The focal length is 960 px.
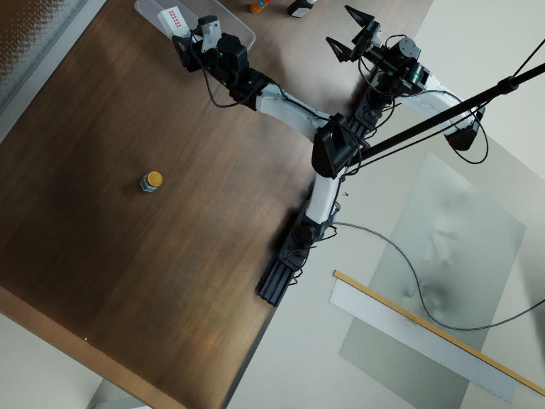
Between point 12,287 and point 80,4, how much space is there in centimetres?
66.6

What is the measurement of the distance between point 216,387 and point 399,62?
97.2 cm

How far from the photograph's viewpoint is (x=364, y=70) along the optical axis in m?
2.848

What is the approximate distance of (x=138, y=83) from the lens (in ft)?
8.152

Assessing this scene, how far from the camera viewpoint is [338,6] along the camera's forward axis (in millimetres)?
2863

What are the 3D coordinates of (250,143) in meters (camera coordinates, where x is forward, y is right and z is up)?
(2.600, -0.061, 0.164)

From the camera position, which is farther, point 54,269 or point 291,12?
point 291,12

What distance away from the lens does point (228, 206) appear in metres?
2.522

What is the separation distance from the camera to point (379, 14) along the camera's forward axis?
9.611 feet

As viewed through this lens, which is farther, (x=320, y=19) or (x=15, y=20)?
(x=320, y=19)

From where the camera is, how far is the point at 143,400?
2.284 m

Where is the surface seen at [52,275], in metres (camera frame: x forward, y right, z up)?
(2.254, -0.517, -0.168)

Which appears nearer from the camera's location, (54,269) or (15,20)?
(15,20)

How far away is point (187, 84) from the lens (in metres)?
2.553

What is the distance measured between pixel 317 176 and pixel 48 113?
677mm

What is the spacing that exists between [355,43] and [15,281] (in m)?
1.102

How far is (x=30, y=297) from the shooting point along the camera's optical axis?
2.217m
